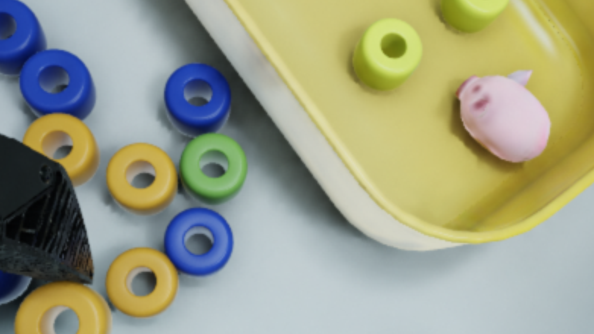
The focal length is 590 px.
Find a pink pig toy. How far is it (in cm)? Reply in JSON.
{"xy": [505, 126], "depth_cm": 25.2}
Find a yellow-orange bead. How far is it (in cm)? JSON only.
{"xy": [37, 318], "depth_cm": 18.1}
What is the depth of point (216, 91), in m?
0.242
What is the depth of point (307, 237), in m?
0.259
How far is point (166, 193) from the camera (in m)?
0.234
